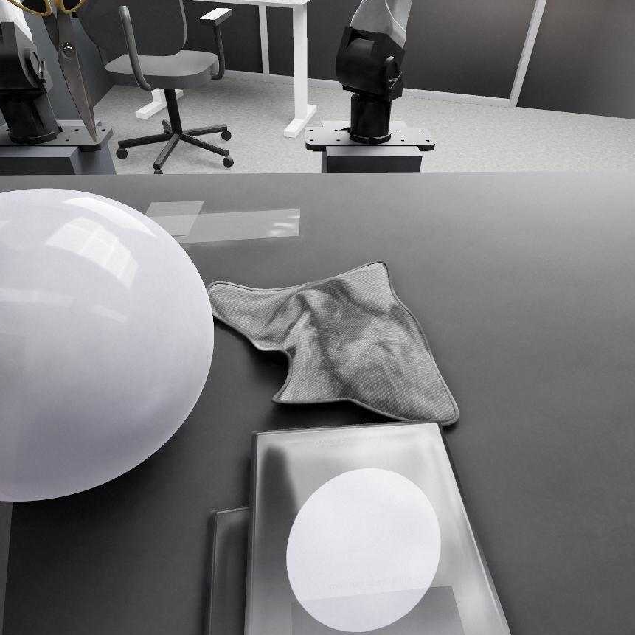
**ok so the yellow handled scissors at pixel 60,26 and the clear tape at pixel 268,221, which one is further away from the camera in this shot
Answer in JSON.**
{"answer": "clear tape"}

**What's the straight distance from the balloon at pixel 116,288 over to the spot at 316,405? Use cm. Answer in JSON.**
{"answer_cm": 17.1}

**Which of the balloon at pixel 116,288 and the spot at 283,439 is at the greater distance from the camera? Answer in JSON.**
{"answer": "spot at 283,439"}

**Camera-to-spot at 316,405 range? Use cm. Answer in JSON.**
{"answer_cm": 33.5}

